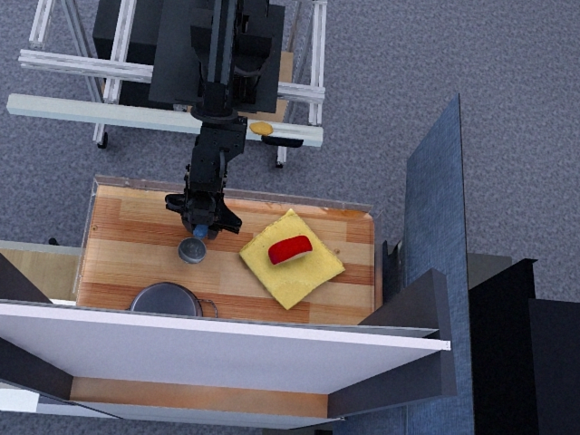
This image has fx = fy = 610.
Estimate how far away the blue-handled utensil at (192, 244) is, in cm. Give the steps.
Actual span ≈ 3.4 cm
Edge pixels: (179, 243), (205, 245)
Span in pixels = √((205 − 179)² + (245 − 243)²) = 26 px
Distance from the camera = focal length × actual span ÷ span in pixels = 610 × 3.4 ÷ 26 = 79.8 cm
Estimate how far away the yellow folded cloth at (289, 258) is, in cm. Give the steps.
Actual span ≈ 10.7 cm
Edge pixels: (265, 229), (314, 288)
Span in pixels = √((314 − 265)² + (288 − 229)²) = 77 px
Distance from the camera = focal length × actual span ÷ span in pixels = 610 × 10.7 ÷ 77 = 84.8 cm
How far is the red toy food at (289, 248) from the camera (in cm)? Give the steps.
Actual span ≈ 6.0 cm
Edge pixels: (269, 256), (310, 242)
Span in pixels = √((310 − 269)² + (256 − 242)²) = 43 px
Distance from the camera = focal length × actual span ÷ span in pixels = 610 × 6.0 ÷ 43 = 85.1 cm
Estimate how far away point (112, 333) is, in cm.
43.4
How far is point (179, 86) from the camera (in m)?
0.918
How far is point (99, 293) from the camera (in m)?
0.807
